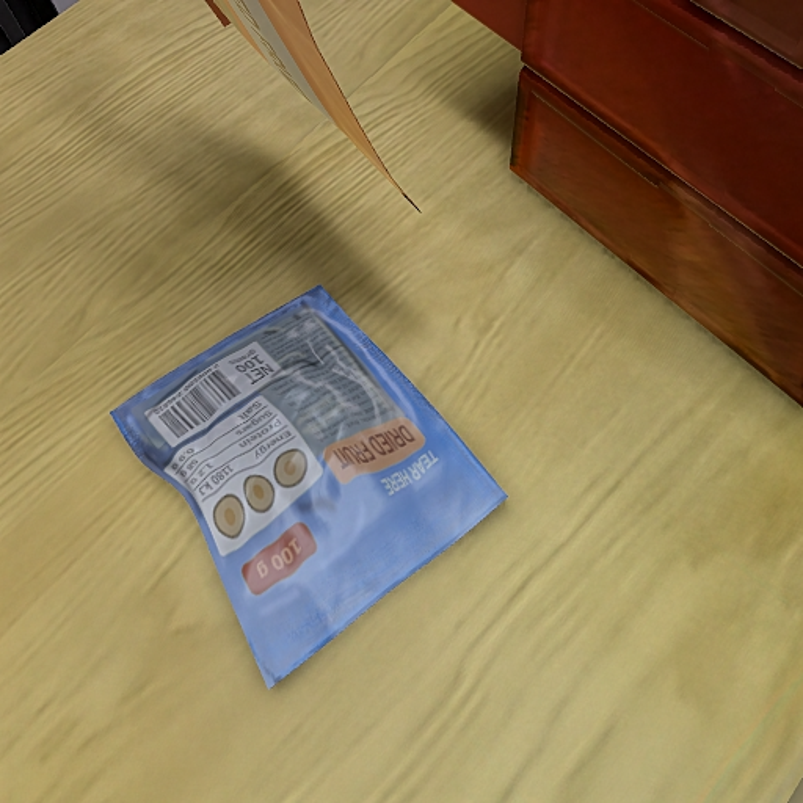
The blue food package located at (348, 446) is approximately 5 inches in width.
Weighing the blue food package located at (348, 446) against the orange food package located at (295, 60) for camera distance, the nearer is the orange food package.
